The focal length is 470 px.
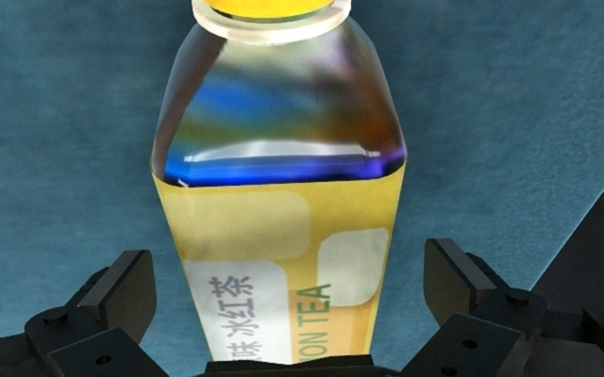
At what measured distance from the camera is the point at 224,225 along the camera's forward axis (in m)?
0.102

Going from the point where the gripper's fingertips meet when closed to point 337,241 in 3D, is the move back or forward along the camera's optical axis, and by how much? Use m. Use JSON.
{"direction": "back", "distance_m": 0.046}

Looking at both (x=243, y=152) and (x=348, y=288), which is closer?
(x=243, y=152)

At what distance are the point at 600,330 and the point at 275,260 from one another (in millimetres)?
69

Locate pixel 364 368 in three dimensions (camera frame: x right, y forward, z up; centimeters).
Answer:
(1.1, 8.4, -3.2)

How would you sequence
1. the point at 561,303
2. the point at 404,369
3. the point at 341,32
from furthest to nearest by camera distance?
the point at 561,303 → the point at 341,32 → the point at 404,369

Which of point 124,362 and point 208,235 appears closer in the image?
point 124,362

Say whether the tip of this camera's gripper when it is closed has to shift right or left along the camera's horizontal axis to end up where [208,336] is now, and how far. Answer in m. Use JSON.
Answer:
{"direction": "left", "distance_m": 0.025}

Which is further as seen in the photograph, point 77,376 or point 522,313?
point 522,313

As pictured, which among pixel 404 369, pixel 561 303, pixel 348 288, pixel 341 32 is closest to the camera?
pixel 404 369

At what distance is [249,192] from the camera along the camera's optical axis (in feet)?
0.312

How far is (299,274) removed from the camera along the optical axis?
0.382 ft

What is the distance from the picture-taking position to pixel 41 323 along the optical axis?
0.100 m

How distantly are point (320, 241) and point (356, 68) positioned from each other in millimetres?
39

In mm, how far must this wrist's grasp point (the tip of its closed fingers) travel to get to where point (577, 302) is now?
229

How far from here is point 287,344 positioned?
0.467ft

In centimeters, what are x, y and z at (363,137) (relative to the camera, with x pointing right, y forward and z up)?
(1.2, 9.1, 1.0)

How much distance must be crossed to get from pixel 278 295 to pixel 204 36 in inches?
2.62

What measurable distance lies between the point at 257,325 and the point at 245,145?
64mm

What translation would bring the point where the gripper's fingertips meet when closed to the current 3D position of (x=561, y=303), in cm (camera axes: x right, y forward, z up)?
(17.4, 15.4, -5.1)

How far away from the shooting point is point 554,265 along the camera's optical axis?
31.7 centimetres

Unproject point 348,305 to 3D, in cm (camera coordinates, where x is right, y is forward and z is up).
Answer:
(1.3, 12.8, -3.2)

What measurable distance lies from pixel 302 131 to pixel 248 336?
7.4 centimetres

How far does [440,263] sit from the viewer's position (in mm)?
133

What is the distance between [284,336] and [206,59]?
0.085 metres

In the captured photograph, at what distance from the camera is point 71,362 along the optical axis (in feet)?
0.256

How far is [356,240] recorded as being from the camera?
10.8cm
